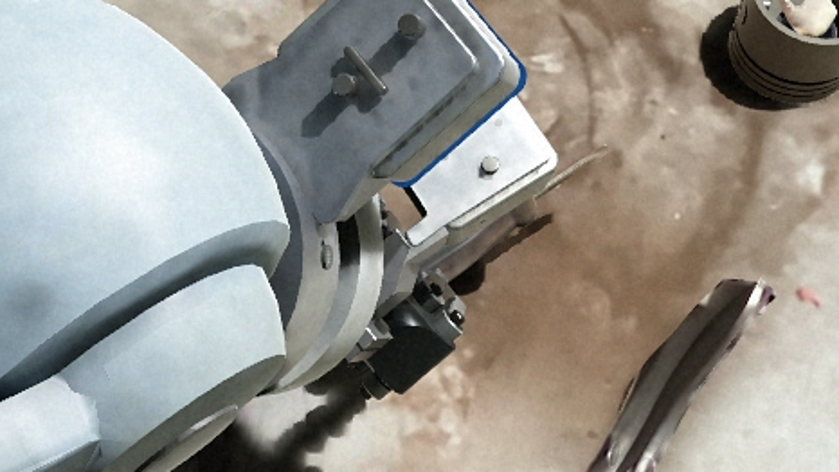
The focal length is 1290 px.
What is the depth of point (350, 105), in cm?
29.6
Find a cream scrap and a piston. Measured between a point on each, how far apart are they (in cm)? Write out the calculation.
Cream scrap: at (818, 8), depth ≈ 60.6 cm
Piston: at (764, 53), depth ≈ 60.6 cm
Offset across the image ≈ 3.3 cm
Depth offset = 60.6 − 60.6 = 0.0 cm
Straight-line distance = √(offset across the image² + depth offset²) = √(3.3² + 0.0²) = 3.3 cm
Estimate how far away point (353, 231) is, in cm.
33.0
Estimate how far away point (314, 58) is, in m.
0.30
